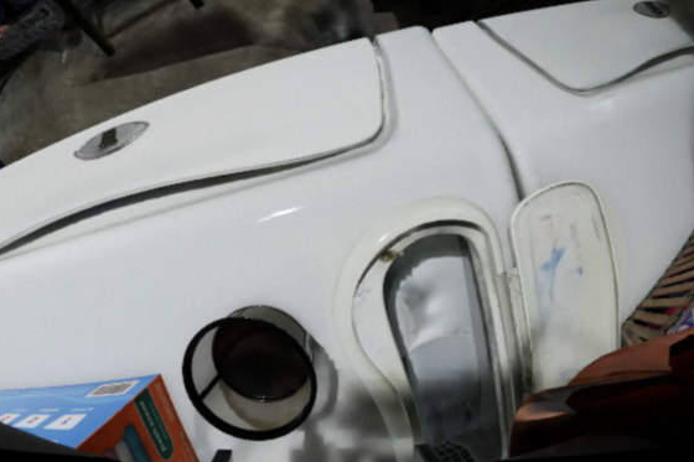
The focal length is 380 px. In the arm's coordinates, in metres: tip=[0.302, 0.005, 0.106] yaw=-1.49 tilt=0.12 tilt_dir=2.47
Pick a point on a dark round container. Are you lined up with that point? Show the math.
Dark round container: at (222, 375)
Spot straight below the gripper: (328, 373)
Gap right in the picture ≈ -0.080 m
Gap up in the picture ≈ -0.005 m
Picture right, in the arm's axes = (cos(yaw), sin(yaw)) = (cos(-1.49), sin(-1.49)) = (0.081, -0.997)
Picture up, in the arm's axes = (-sin(yaw), cos(yaw)) = (0.997, 0.081)
Move = gap right × picture right + gap up × picture up = -0.080 × (0.081, -0.997) + (-0.005) × (0.997, 0.081) = (-0.011, 0.079) m
Target = tip + move = (0.302, 0.005) + (-0.011, 0.079) = (0.291, 0.084) m
Length of the move = √((-0.011)² + 0.079²) = 0.080 m
Lined up (within 0.02 m)? 0.080 ≥ 0.02, so no
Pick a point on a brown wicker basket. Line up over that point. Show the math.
Brown wicker basket: at (631, 337)
Spot straight below the gripper: (328, 373)
Gap right in the picture ≈ 0.244 m
Gap up in the picture ≈ 0.018 m
Picture right, in the arm's axes = (cos(yaw), sin(yaw)) = (cos(-1.49), sin(-1.49)) = (0.081, -0.997)
Picture up, in the arm's axes = (-sin(yaw), cos(yaw)) = (0.997, 0.081)
Move = gap right × picture right + gap up × picture up = 0.244 × (0.081, -0.997) + 0.018 × (0.997, 0.081) = (0.038, -0.242) m
Target = tip + move = (0.302, 0.005) + (0.038, -0.242) = (0.340, -0.237) m
Length of the move = √(0.038² + (-0.242)²) = 0.245 m
Lined up before moving (within 0.02 m)? 0.245 ≥ 0.02, so no
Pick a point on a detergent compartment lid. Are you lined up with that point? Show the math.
Detergent compartment lid: at (574, 287)
Spot straight below the gripper: (328, 373)
Gap right in the picture ≈ 0.194 m
Gap up in the picture ≈ 0.060 m
Picture right, in the arm's axes = (cos(yaw), sin(yaw)) = (cos(-1.49), sin(-1.49)) = (0.081, -0.997)
Picture up, in the arm's axes = (-sin(yaw), cos(yaw)) = (0.997, 0.081)
Move = gap right × picture right + gap up × picture up = 0.194 × (0.081, -0.997) + 0.060 × (0.997, 0.081) = (0.076, -0.189) m
Target = tip + move = (0.302, 0.005) + (0.076, -0.189) = (0.378, -0.184) m
Length of the move = √(0.076² + (-0.189)²) = 0.204 m
Lined up (within 0.02 m)? 0.204 ≥ 0.02, so no
